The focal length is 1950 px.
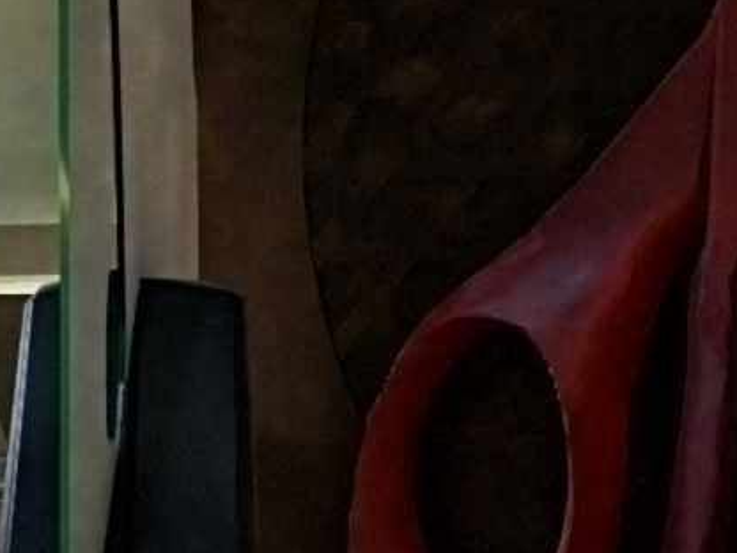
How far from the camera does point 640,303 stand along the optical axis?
10.02 inches

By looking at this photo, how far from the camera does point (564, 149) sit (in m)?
0.29

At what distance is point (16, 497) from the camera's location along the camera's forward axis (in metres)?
0.10

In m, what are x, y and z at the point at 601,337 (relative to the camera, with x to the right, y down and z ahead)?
(0.029, 0.008, 0.248)

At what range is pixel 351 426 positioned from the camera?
28.8 centimetres

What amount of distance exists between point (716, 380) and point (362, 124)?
8.7 cm

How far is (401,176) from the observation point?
0.30 meters

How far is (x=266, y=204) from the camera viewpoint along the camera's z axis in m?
0.31

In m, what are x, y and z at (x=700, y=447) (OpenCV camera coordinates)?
(0.040, 0.020, 0.240)

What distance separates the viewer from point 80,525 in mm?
90

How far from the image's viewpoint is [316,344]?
296 millimetres

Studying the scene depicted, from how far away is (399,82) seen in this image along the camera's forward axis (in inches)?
12.03

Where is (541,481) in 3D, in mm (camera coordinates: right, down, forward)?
(24, 28, 272)
